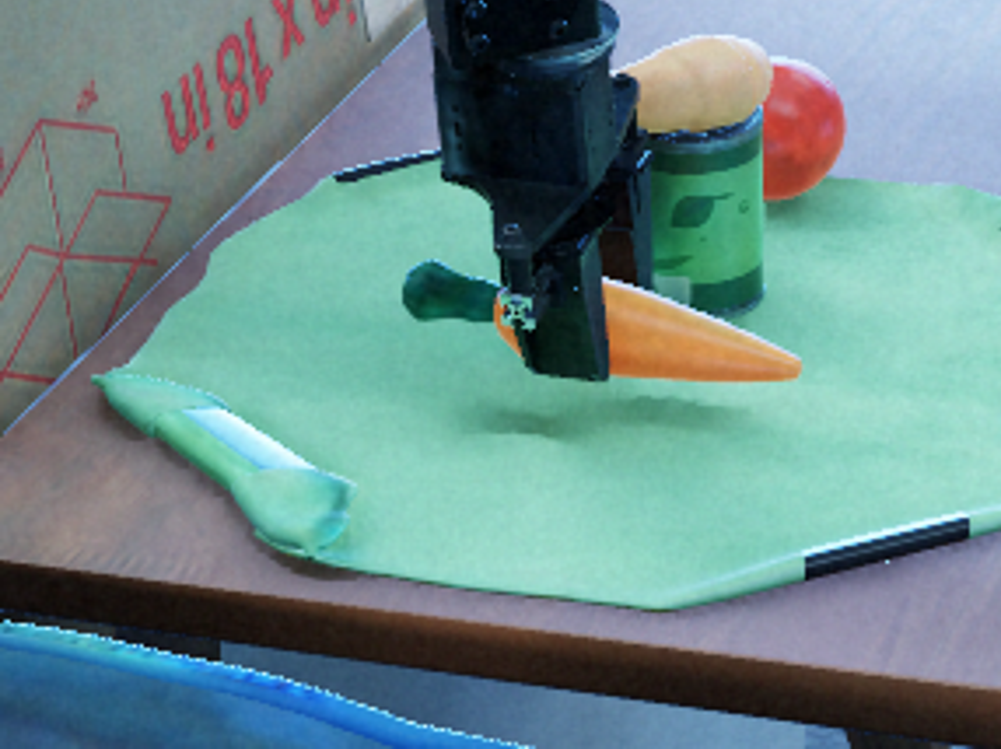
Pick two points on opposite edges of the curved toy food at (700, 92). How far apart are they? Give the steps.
True span: about 2.9 cm
Endpoints: (682, 40), (712, 128)
Span in the image = sqrt((712 - 682)^2 + (128 - 40)^2) = 93 px
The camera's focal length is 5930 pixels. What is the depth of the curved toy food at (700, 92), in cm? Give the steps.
Depth = focal length * true span / span in the image = 5930 * 2.9 / 93 = 184.9 cm
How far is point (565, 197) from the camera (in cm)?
169.9
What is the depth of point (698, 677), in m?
1.619
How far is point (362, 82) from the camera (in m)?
1.993
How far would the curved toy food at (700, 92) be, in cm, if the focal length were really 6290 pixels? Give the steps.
Depth = focal length * true span / span in the image = 6290 * 2.9 / 93 = 196.1 cm
